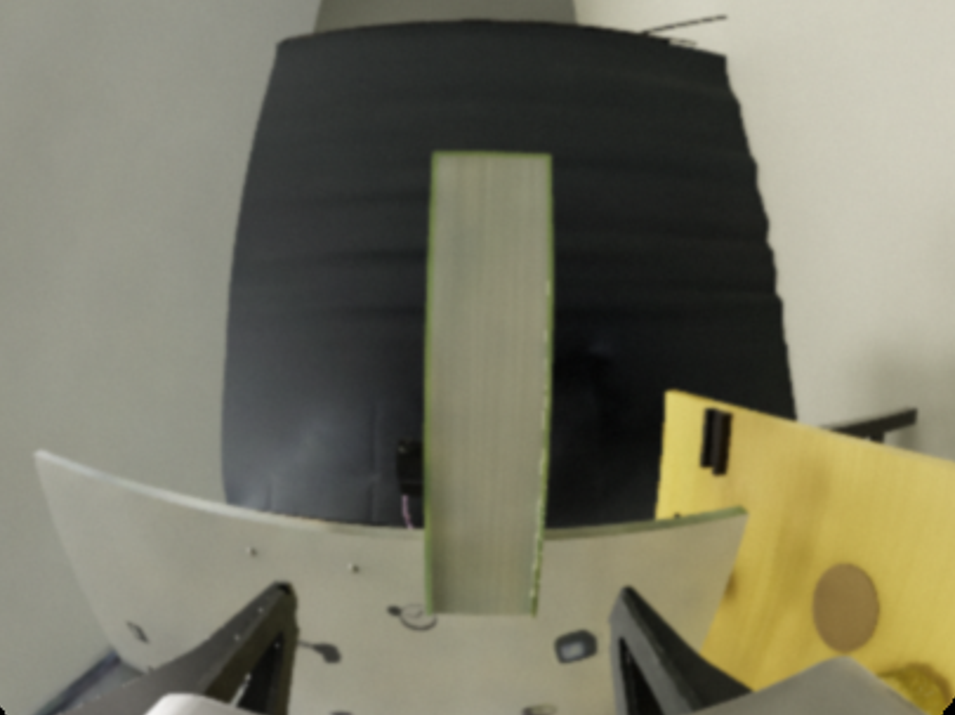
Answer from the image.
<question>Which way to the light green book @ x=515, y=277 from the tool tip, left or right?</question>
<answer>Right.</answer>
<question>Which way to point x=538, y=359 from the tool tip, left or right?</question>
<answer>Right.</answer>
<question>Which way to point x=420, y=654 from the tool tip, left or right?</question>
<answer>Left.</answer>
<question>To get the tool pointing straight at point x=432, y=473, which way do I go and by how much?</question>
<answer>Left: 0.007m, then up: 0.011m.</answer>
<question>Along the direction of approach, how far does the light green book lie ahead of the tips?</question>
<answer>Roughly 0.073m.</answer>
